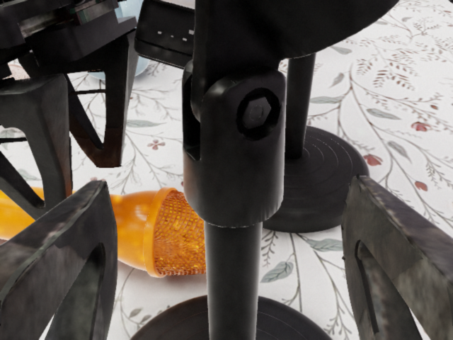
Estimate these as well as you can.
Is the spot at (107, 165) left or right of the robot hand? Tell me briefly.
I'd say left.
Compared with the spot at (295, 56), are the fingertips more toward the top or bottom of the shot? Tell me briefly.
The fingertips are nearer the bottom of the shot than the spot at (295, 56).
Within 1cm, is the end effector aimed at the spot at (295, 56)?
No.
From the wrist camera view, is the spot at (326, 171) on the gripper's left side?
No.
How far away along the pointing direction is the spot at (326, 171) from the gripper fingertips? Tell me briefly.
Still 15.9cm.
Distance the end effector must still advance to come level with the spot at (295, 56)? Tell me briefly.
1.5cm more.
